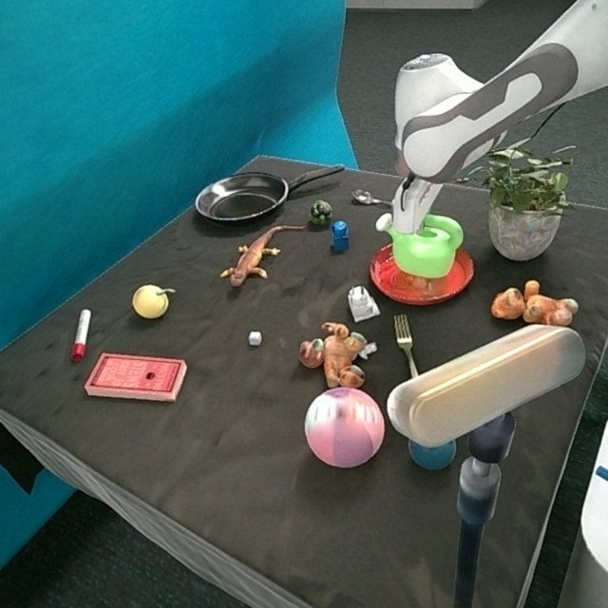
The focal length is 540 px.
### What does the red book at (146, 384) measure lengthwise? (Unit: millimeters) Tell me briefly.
About 166 millimeters.

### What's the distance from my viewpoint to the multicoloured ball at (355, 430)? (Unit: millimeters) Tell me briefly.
About 715 millimeters.

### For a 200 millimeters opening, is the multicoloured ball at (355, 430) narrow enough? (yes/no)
Yes

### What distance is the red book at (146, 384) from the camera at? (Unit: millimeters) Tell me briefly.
927 millimeters from the camera.

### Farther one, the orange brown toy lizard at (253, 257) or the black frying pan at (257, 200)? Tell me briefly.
The black frying pan, by depth.

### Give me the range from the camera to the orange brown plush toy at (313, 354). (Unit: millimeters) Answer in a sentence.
I'd say 901 millimeters.

